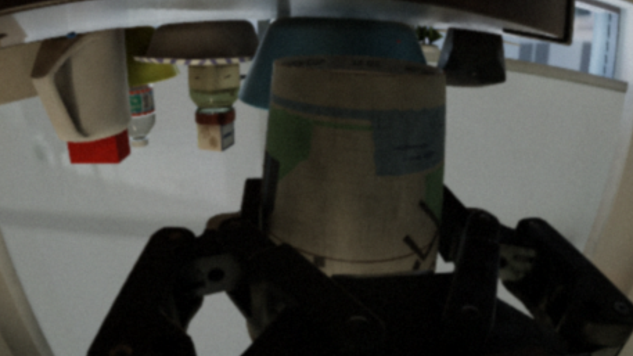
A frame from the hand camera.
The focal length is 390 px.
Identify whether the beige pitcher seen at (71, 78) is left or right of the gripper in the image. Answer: left
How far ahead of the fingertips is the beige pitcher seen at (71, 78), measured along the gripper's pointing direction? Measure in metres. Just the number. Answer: 0.161
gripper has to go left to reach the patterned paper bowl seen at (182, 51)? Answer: yep
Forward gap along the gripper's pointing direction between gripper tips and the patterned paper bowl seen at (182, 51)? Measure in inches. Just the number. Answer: 8.0
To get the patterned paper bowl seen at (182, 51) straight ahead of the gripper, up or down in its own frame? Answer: up
